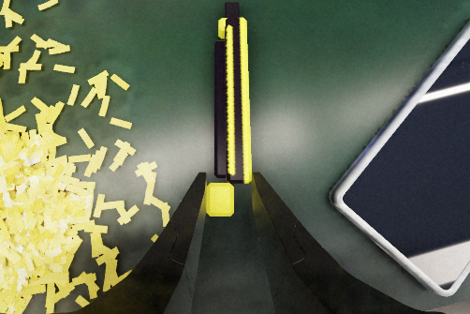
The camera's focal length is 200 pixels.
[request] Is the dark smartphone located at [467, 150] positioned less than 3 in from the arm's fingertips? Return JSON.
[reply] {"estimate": false}
